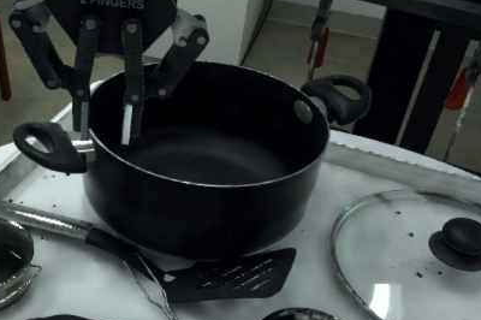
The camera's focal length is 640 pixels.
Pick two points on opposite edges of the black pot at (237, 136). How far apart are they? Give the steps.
Real size ≈ 27.6 cm
Edges: (13, 141), (319, 173)
Apparent size = √((319 − 13)² + (173 − 141)²) = 308 px
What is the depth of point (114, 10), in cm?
40.6
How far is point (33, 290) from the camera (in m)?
0.579
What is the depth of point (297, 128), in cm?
70.6
